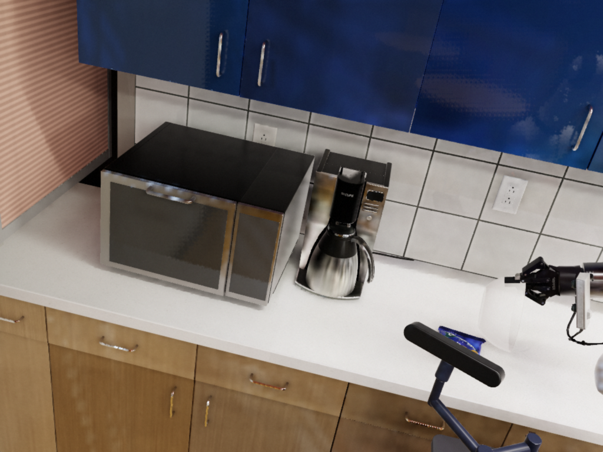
Q: Which sits closer to the camera, the steel coffee carafe @ (331, 281) or the translucent bowl @ (506, 314), in this frame? Tell me briefly.
A: The nearer one is the translucent bowl.
Q: what is distance of the microwave @ (153, 202) to the camera
[feet] Tell me briefly.
A: Approximately 5.1 feet.
Q: From the camera, how far is the spot at (88, 165) (feet)? Tell me briefly.
A: Looks like 7.1 feet.
Q: Tell me how much more distant the spot at (314, 110) is than the spot at (589, 36). [feet] Tell me briefly.
A: Depth difference is 0.6 feet.
Q: How distant is the microwave @ (153, 202) from the translucent bowl @ (506, 314) (feet)? Tell me briefly.
A: The distance is about 3.1 feet.
